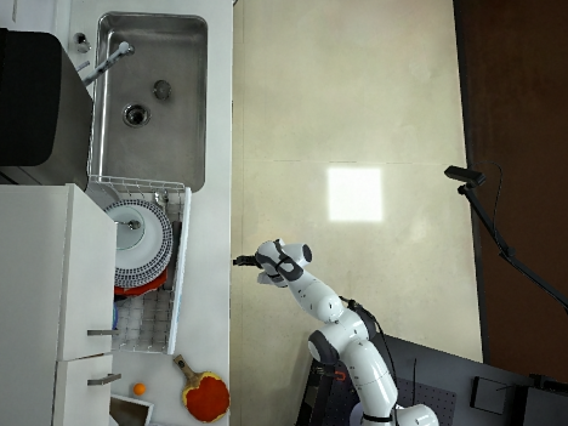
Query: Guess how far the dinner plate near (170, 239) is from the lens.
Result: 1.95 m
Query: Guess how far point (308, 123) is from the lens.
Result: 3.12 m
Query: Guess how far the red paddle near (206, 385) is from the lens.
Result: 1.95 m
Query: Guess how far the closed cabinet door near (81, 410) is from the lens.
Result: 1.17 m
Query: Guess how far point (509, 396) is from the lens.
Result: 2.10 m
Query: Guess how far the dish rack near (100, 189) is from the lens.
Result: 2.05 m
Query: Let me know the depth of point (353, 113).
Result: 3.15 m
